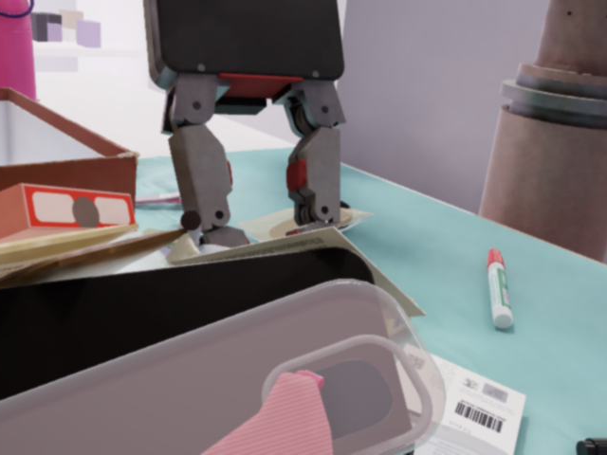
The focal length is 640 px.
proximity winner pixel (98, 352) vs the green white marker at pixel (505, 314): pixel (98, 352)
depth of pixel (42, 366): 190 millimetres
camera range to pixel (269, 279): 197 millimetres
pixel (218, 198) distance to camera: 437 millimetres
